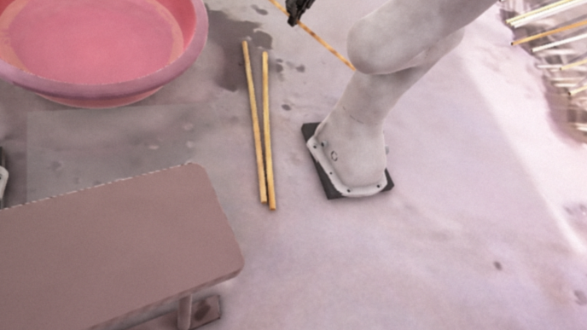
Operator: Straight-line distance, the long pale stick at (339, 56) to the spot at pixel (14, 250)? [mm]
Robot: approx. 828 millimetres
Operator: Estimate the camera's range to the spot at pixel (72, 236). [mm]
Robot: approx. 552 millimetres
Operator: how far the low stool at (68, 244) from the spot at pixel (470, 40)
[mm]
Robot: approx. 1444 millimetres
